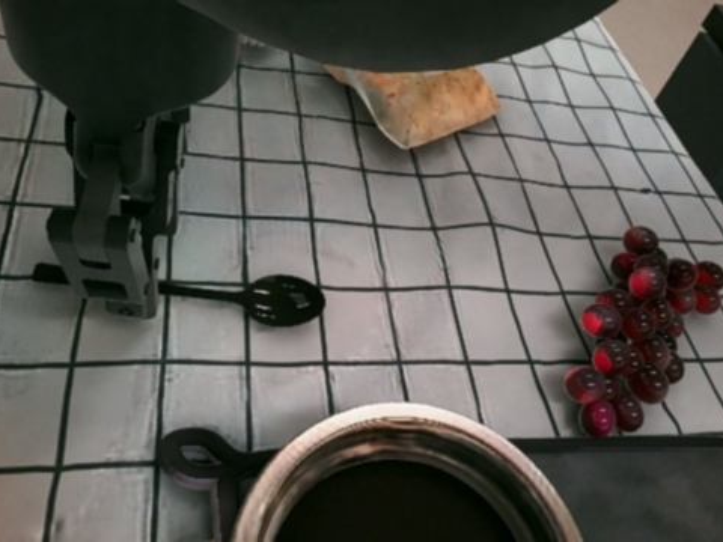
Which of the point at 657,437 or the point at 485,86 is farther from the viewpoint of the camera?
the point at 485,86

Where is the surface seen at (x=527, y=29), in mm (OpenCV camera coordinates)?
(19, -28, 78)

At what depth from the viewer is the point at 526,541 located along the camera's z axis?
0.270 metres

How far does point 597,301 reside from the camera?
0.373 metres

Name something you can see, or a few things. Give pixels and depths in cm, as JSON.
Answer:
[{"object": "black spoon", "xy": [277, 309], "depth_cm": 34.8}]

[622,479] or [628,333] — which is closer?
[622,479]

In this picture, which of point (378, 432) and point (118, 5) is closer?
point (118, 5)

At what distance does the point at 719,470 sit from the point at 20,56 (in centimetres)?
35.4

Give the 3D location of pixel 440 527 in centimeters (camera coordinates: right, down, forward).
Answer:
(3.2, 10.4, 27.3)

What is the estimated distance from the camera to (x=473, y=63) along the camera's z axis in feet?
0.297

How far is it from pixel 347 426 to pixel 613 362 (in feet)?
0.511

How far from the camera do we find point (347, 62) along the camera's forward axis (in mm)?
92

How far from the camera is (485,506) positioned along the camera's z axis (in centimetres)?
28.3

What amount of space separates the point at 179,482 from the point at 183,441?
0.054 feet

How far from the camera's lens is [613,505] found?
1.021 ft

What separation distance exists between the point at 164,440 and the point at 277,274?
3.97 inches

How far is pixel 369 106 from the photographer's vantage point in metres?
0.452

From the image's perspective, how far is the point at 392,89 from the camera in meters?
0.440
